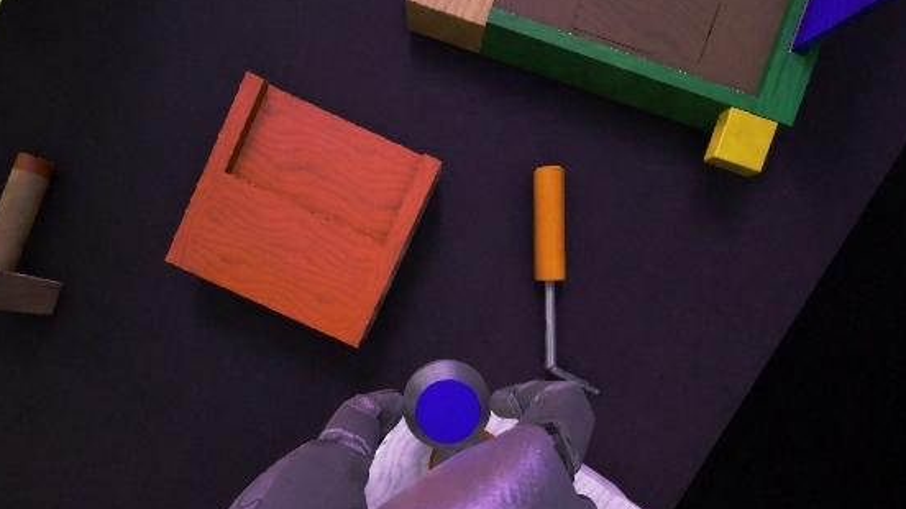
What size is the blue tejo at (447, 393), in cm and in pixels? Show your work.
Real size ≈ 4.3 cm
Opposite edges: (447, 359), (447, 449)
Size in pixels = 449 - 359 = 90 px
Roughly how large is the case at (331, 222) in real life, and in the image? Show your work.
Real size ≈ 13.4 cm
Opposite edges: (205, 165), (403, 255)
Size in pixels = √((403 - 205)² + (255 - 165)²) = 217 px
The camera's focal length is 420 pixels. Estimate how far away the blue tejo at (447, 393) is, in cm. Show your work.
Depth = focal length × real size / size in pixels = 420 × 4.3 / 90 = 20.1 cm
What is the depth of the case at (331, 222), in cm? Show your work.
Depth = focal length × real size / size in pixels = 420 × 13.4 / 217 = 25.9 cm
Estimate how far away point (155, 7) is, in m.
0.30
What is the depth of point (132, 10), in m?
0.30
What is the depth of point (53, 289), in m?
0.30
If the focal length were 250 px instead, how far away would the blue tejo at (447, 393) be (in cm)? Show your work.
Depth = focal length × real size / size in pixels = 250 × 4.3 / 90 = 11.9 cm
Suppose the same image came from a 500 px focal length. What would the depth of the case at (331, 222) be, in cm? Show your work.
Depth = focal length × real size / size in pixels = 500 × 13.4 / 217 = 30.9 cm
